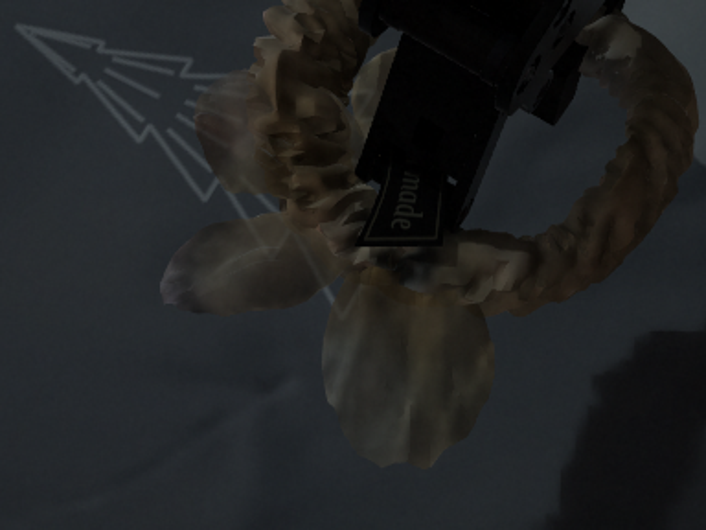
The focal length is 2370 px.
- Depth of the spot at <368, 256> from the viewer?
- approx. 35.7 cm
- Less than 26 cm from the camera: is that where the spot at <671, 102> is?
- no
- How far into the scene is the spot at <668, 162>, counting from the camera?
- approx. 36.7 cm
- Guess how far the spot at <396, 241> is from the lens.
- approx. 35.6 cm
